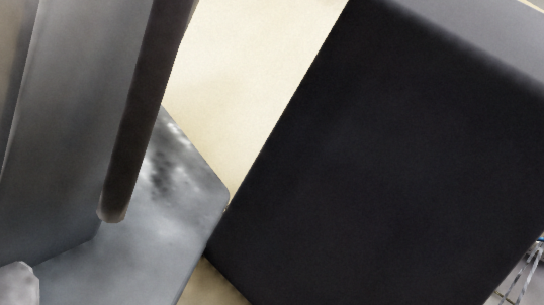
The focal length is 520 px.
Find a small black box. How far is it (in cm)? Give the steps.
Position in the image: (433, 57)
Endpoints: (288, 103), (532, 246)
Apparent span = √((532 − 288)² + (246 − 103)²) = 283 px
True span ≈ 10.8 cm
Distance from the camera = focal length × true span / apparent span = 520 × 10.8 / 283 = 19.8 cm
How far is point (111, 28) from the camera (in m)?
0.143
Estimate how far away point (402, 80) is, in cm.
19.3
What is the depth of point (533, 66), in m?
0.180
